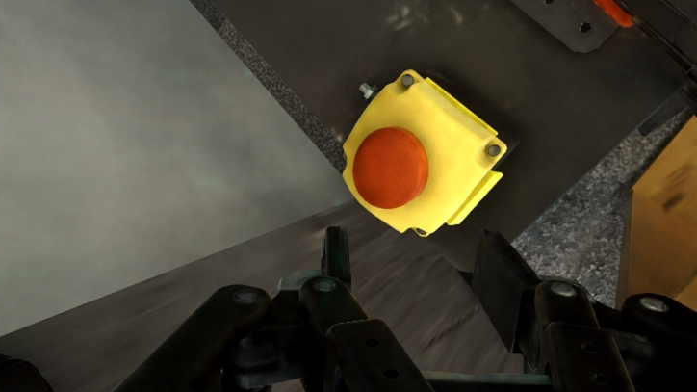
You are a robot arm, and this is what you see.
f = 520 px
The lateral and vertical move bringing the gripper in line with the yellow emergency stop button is 3 cm right and 1 cm up.
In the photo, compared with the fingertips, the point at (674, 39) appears higher.
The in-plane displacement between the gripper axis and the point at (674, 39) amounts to 13 cm right and 6 cm up.
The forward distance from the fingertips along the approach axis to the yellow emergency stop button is 10 cm.
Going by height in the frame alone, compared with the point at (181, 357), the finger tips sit higher.
